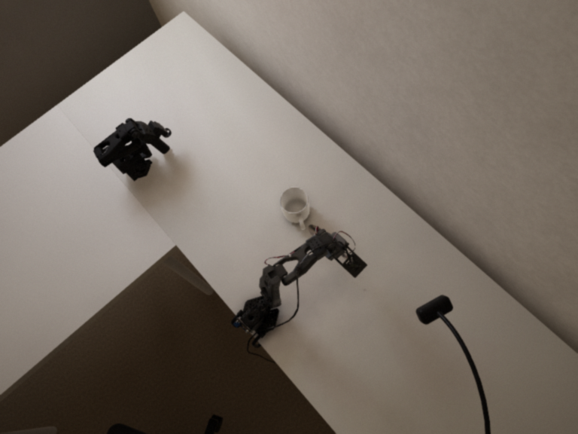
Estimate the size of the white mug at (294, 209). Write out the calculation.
True size ≈ 11.1 cm
Edge pixels: (294, 186), (294, 222)
Apparent size = 222 − 186 = 36 px
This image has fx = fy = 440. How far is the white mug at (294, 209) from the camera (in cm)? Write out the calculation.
Depth = focal length × true size / apparent size = 440 × 11.1 / 36 = 135.7 cm
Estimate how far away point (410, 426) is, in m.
1.133
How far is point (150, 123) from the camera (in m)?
1.399
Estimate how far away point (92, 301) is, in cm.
134.2
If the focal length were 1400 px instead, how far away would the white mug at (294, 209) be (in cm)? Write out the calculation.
Depth = focal length × true size / apparent size = 1400 × 11.1 / 36 = 431.7 cm
